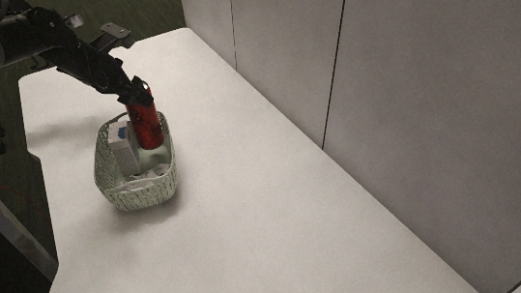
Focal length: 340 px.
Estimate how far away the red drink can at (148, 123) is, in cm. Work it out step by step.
Actual span ≈ 5.5 cm
Opposite edges: (133, 129), (159, 120)
Apparent span = √((159 - 133)² + (129 - 120)²) = 28 px
Depth = focal length · actual span / apparent span = 340 · 5.5 / 28 = 66.8 cm
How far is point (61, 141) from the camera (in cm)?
86.4
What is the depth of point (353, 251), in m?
0.60
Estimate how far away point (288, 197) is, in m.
0.69
